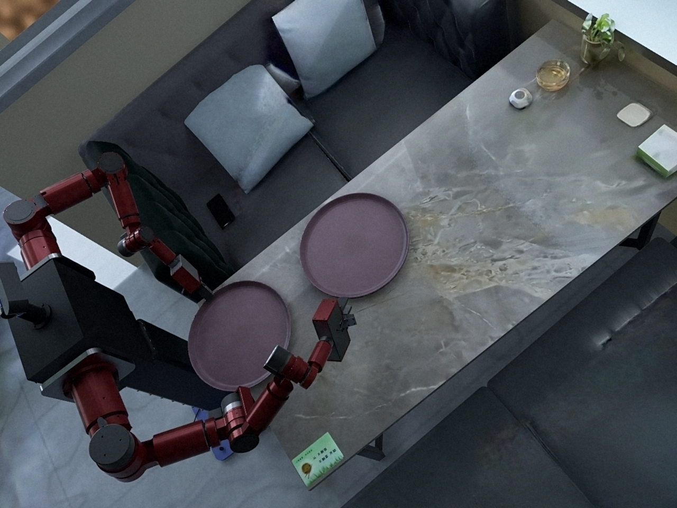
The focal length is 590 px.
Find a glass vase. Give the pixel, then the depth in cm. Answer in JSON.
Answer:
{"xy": [592, 29], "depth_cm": 172.5}

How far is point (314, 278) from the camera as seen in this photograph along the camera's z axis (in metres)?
1.829

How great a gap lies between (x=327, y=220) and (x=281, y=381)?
2.010 ft

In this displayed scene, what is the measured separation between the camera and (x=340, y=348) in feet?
5.183

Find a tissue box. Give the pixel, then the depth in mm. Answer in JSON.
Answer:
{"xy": [666, 146], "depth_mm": 1620}

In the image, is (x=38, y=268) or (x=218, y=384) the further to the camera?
(x=218, y=384)

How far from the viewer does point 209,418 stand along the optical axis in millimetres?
1571

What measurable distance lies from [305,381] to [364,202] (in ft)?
2.203

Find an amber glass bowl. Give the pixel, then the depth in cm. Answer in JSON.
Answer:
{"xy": [549, 80], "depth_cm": 184.2}

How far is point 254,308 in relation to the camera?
1.863 m

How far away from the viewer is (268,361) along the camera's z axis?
142.4 cm

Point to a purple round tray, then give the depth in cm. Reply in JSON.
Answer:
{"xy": [368, 229], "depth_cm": 183.9}

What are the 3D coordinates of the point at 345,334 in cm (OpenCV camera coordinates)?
(1.9, 21.9, 161.0)

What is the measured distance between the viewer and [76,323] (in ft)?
5.007

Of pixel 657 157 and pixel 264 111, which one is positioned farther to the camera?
pixel 264 111

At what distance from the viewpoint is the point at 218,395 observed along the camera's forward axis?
90.44 inches

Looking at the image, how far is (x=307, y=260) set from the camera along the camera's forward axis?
1863 mm

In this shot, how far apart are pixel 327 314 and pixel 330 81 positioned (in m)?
1.258

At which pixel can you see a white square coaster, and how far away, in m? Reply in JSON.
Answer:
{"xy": [635, 118], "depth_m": 1.713}

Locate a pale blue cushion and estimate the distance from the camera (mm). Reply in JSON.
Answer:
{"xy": [256, 106], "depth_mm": 2352}

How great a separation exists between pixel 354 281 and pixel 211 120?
3.250 feet

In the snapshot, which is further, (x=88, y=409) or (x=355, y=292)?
(x=355, y=292)

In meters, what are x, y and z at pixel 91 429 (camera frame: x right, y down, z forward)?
(-0.615, 0.436, 1.472)
